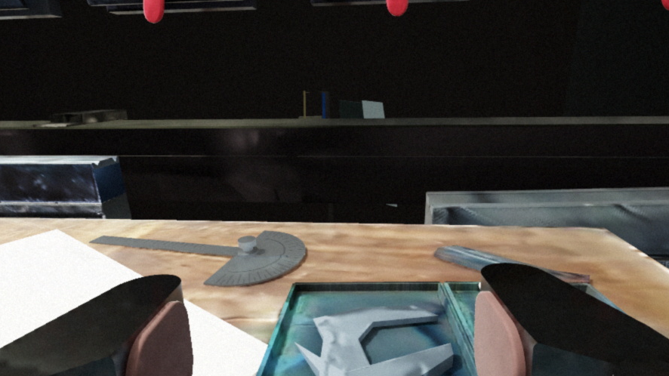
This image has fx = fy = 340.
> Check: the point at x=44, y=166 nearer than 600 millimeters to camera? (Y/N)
Y.
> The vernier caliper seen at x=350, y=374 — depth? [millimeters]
147
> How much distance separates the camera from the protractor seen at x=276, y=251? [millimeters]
282
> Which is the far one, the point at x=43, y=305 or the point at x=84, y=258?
point at x=84, y=258
